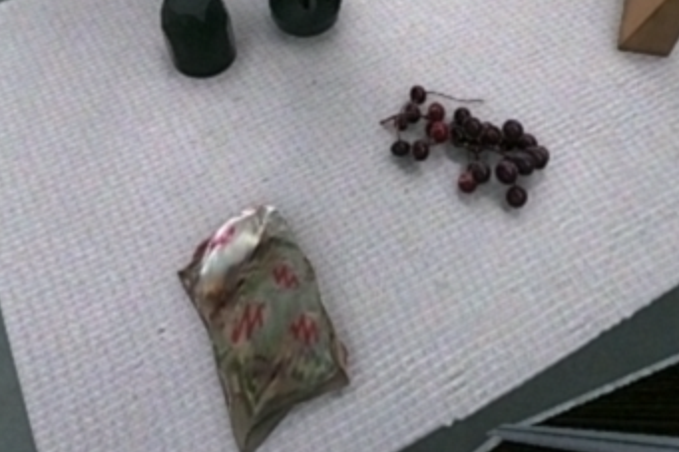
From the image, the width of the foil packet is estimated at 10.2 centimetres.
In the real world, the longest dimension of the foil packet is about 16.0 centimetres.
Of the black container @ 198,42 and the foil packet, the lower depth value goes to the foil packet.
